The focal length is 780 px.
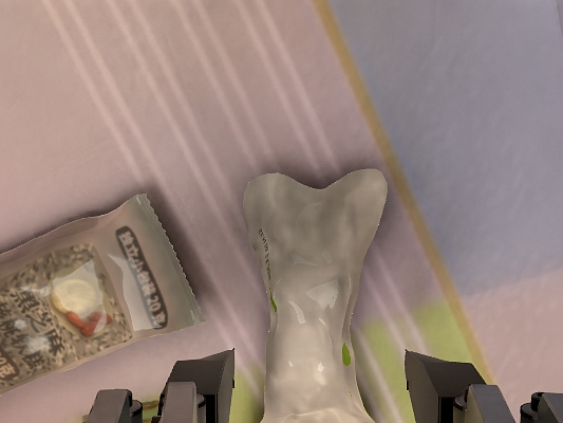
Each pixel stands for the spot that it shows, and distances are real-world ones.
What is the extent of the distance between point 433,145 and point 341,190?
34 millimetres

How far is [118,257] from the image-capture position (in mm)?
227

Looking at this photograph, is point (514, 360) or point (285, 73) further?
point (514, 360)

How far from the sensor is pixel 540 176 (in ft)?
0.777

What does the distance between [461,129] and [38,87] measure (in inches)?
4.96

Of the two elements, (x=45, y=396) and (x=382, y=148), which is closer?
(x=382, y=148)

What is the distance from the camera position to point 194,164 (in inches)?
9.35

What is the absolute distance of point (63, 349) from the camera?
234 millimetres

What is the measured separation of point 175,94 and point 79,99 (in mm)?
29

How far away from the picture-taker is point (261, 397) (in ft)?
0.857

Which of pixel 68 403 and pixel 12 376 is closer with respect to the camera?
pixel 12 376

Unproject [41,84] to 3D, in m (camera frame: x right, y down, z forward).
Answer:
(-0.071, -0.038, 0.232)

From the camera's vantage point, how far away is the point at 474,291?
0.814 feet

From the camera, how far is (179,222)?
0.244 metres

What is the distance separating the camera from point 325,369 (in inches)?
9.25

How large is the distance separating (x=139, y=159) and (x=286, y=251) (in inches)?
2.10

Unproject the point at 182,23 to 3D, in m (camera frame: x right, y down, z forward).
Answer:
(-0.028, -0.053, 0.223)
